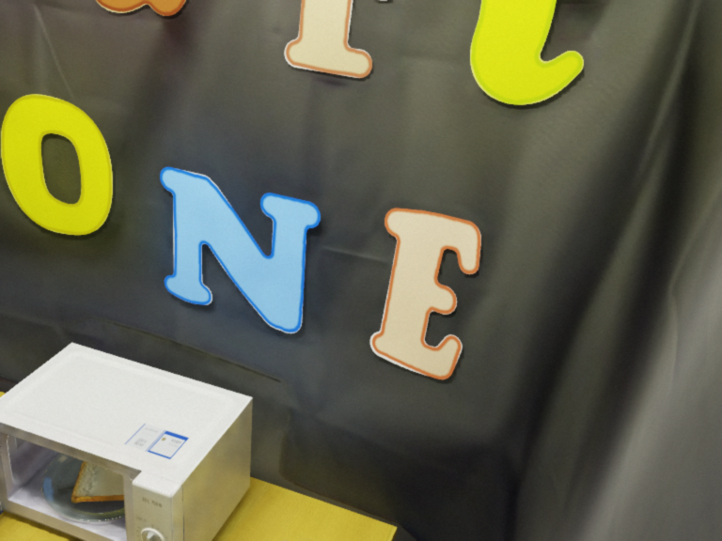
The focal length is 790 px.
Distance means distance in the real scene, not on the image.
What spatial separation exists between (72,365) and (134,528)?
0.39 m

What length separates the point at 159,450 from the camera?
141.0 cm

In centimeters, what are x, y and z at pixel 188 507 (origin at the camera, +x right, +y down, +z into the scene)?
(-30.5, 41.9, 139.6)

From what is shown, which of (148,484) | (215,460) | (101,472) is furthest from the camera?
(101,472)

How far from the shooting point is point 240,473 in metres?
1.60

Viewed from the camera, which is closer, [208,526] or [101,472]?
[208,526]

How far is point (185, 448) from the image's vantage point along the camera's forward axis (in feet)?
4.66

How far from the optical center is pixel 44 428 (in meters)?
1.44

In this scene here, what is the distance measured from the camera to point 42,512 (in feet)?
5.00

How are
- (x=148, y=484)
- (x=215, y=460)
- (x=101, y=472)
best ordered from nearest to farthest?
(x=148, y=484), (x=215, y=460), (x=101, y=472)

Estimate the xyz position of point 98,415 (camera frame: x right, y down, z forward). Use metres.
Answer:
(-0.492, 0.272, 1.478)

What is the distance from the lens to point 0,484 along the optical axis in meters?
1.53

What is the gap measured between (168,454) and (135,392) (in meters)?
0.20

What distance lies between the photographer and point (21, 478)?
1.58 m

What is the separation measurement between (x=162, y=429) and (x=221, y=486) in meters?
0.17

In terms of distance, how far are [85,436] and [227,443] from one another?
0.26 meters

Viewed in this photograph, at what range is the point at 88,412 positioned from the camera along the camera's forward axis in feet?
4.87

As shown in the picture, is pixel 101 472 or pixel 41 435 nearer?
pixel 41 435

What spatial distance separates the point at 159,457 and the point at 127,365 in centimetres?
29.6

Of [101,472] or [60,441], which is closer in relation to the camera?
[60,441]

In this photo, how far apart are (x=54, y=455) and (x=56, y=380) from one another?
0.20 metres

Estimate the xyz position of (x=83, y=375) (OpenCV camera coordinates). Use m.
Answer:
(-0.556, 0.210, 1.582)

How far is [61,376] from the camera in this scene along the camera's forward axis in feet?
5.16
